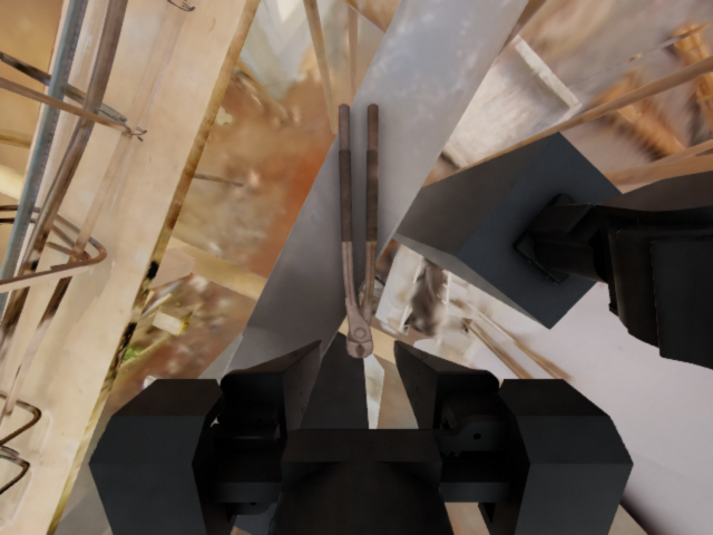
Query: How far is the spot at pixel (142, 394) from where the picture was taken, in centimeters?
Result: 8.8 cm
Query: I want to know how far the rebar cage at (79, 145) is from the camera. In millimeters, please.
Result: 249 mm
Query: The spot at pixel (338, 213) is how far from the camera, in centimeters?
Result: 21.0 cm
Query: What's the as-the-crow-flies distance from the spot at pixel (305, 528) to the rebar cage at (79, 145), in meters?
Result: 0.408 m
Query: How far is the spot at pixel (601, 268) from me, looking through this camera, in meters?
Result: 0.161 m
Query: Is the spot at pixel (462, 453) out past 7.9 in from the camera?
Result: no
